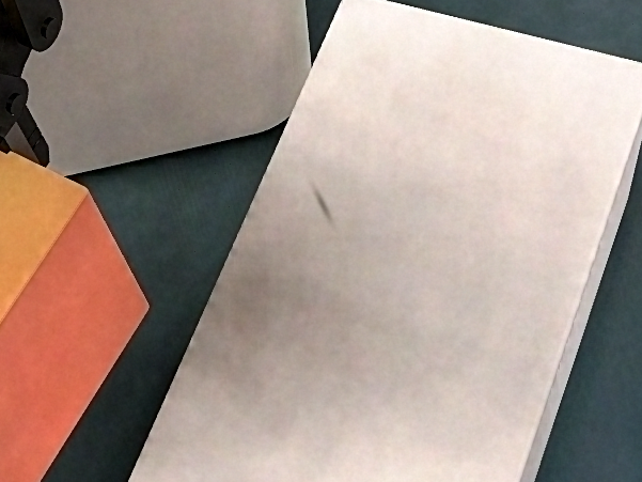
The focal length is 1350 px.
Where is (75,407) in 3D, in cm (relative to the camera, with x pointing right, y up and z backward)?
(-6.5, -4.4, -35.5)

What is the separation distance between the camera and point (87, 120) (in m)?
0.477

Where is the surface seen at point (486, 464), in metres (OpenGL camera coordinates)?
(0.044, -0.060, -0.364)

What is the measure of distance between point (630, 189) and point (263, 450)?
18.8 cm

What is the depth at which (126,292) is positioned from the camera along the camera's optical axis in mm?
355

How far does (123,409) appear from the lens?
1.532 feet

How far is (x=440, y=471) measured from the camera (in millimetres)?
364

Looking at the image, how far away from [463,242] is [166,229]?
14.3 cm

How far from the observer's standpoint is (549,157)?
405 millimetres

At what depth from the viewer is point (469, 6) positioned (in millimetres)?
532

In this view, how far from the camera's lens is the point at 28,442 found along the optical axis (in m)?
0.338

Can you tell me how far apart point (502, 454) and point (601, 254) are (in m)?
0.087

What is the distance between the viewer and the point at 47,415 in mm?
341

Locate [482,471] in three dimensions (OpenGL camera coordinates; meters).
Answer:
(0.043, -0.062, -0.363)

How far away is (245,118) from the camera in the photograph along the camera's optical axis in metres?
0.497

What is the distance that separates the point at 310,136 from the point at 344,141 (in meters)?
0.011
